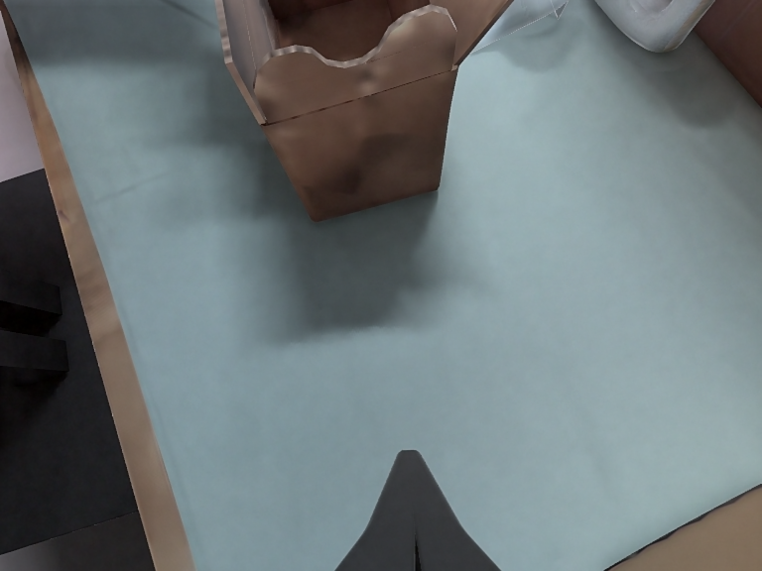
For the jaws to reach the point at [532, 94], they need to travel 4.7 inches to the right, 3.3 inches up and 14.2 inches forward.
Measured against the claw, the point at [753, 137] lies right.
The point at [695, 328] lies to the gripper's right.
Ignoring sideways offset, the point at [753, 137] is ahead of the fingertips along the approach axis by 12.7 inches.
The forward distance from the fingertips along the approach axis to the point at [695, 328] is 9.1 inches.
